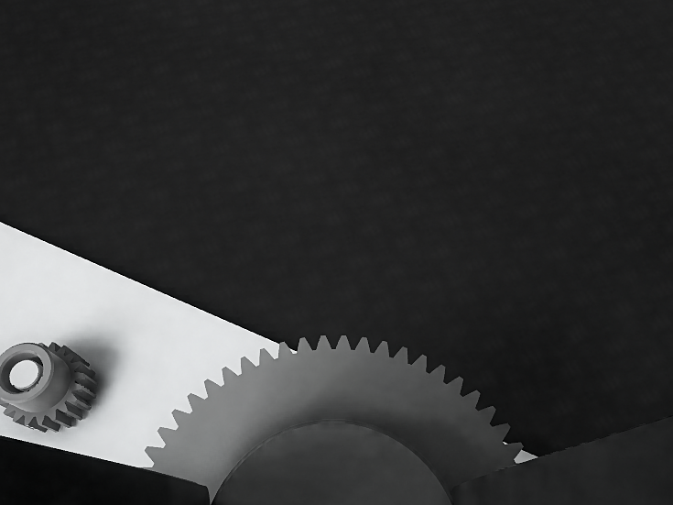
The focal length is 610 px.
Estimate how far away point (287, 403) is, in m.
0.092
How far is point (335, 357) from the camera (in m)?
0.095
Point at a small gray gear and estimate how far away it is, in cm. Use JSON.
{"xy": [71, 378], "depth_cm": 16.2}
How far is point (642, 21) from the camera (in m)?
0.238
